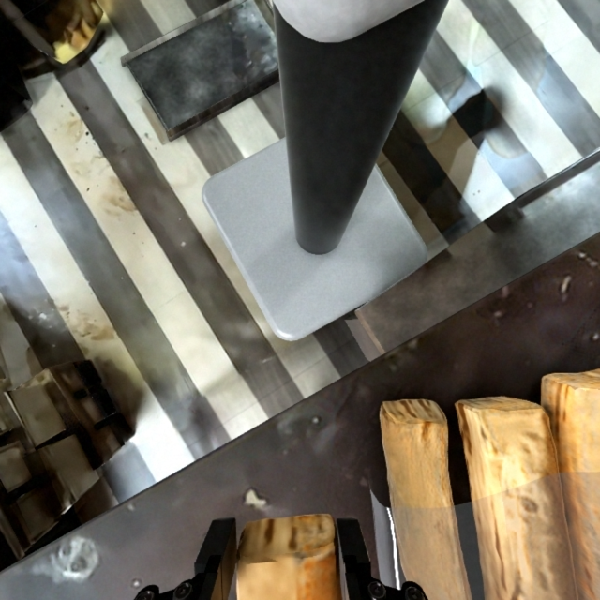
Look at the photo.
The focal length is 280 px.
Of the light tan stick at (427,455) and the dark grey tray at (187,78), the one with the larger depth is the dark grey tray.
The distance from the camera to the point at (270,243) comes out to 30.3 inches.
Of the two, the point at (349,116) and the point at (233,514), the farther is the point at (349,116).
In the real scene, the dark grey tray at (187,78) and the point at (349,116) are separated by 46.2 inches, point to point.
